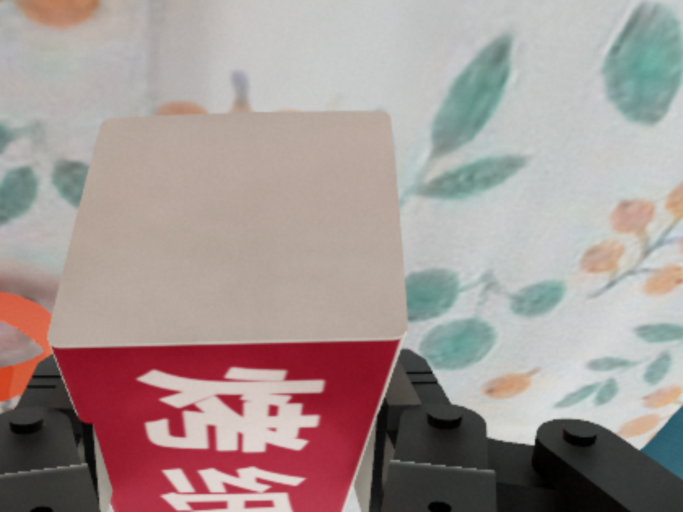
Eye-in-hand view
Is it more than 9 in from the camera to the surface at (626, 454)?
No.
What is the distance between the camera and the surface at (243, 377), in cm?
Estimated at 10.9 cm.
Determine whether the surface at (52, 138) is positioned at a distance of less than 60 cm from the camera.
Yes.
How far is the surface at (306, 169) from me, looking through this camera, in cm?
That's 12.3 cm.
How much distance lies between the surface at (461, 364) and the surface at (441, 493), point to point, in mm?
Just about 275 mm.
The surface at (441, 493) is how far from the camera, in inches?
Depth: 3.4 in.
